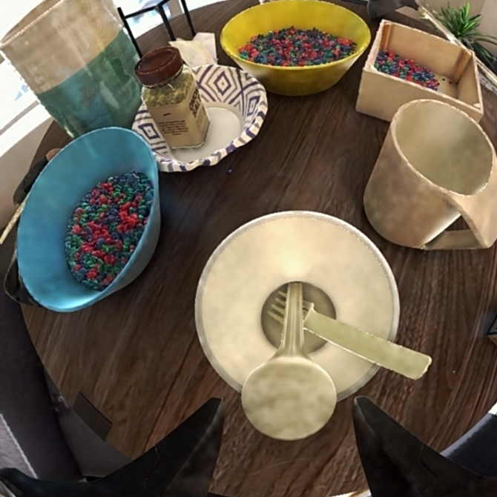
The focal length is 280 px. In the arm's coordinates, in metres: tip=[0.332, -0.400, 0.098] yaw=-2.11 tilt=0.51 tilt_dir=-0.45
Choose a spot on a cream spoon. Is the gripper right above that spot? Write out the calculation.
Cream spoon: at (286, 385)
Spot straight below the gripper: (289, 403)
Gap right in the picture: about -0.001 m
Gap up in the picture: about 0.010 m
Picture right, in the arm's axes = (cos(yaw), sin(yaw)) = (cos(-2.11), sin(-2.11)) = (-0.513, -0.858)
Picture up, in the arm's axes = (-sin(yaw), cos(yaw)) = (0.858, -0.513)
Move = gap right * picture right + gap up * picture up = -0.001 * (-0.513, -0.858) + 0.010 * (0.858, -0.513) = (0.009, -0.004) m
Goal = tip + move = (0.332, -0.400) + (0.009, -0.004) = (0.341, -0.404) m
Length of the move = sqrt(0.009^2 + (-0.004)^2) = 0.010 m
Lined up (within 0.02 m)? 0.010 < 0.02, so yes
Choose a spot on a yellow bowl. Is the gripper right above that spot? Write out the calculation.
Yellow bowl: at (292, 41)
Spot straight below the gripper: (289, 403)
Gap right in the picture: about 0.005 m
Gap up in the picture: about 0.377 m
Picture right, in the arm's axes = (cos(yaw), sin(yaw)) = (cos(-2.11), sin(-2.11)) = (-0.513, -0.858)
Picture up, in the arm's axes = (-sin(yaw), cos(yaw)) = (0.858, -0.513)
Move = gap right * picture right + gap up * picture up = 0.005 * (-0.513, -0.858) + 0.377 * (0.858, -0.513) = (0.321, -0.198) m
Goal = tip + move = (0.332, -0.400) + (0.321, -0.198) = (0.653, -0.598) m
Length of the move = sqrt(0.321^2 + (-0.198)^2) = 0.377 m
Lined up (within 0.02 m)? 0.377 >= 0.02, so no
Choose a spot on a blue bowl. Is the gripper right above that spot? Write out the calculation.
Blue bowl: at (94, 198)
Spot straight below the gripper: (289, 403)
Gap right in the picture: about -0.214 m
Gap up in the picture: about 0.151 m
Picture right, in the arm's axes = (cos(yaw), sin(yaw)) = (cos(-2.11), sin(-2.11)) = (-0.513, -0.858)
Picture up, in the arm's axes = (-sin(yaw), cos(yaw)) = (0.858, -0.513)
Move = gap right * picture right + gap up * picture up = -0.214 * (-0.513, -0.858) + 0.151 * (0.858, -0.513) = (0.239, 0.106) m
Goal = tip + move = (0.332, -0.400) + (0.239, 0.106) = (0.571, -0.294) m
Length of the move = sqrt(0.239^2 + 0.106^2) = 0.261 m
Lined up (within 0.02 m)? 0.261 >= 0.02, so no
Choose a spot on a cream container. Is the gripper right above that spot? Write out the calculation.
Cream container: at (417, 181)
Spot straight below the gripper: (289, 403)
Gap right in the picture: about 0.074 m
Gap up in the picture: about 0.108 m
Picture right, in the arm's axes = (cos(yaw), sin(yaw)) = (cos(-2.11), sin(-2.11)) = (-0.513, -0.858)
Picture up, in the arm's axes = (-sin(yaw), cos(yaw)) = (0.858, -0.513)
Move = gap right * picture right + gap up * picture up = 0.074 * (-0.513, -0.858) + 0.108 * (0.858, -0.513) = (0.055, -0.119) m
Goal = tip + move = (0.332, -0.400) + (0.055, -0.119) = (0.387, -0.519) m
Length of the move = sqrt(0.055^2 + (-0.119)^2) = 0.131 m
Lined up (within 0.02 m)? 0.131 >= 0.02, so no
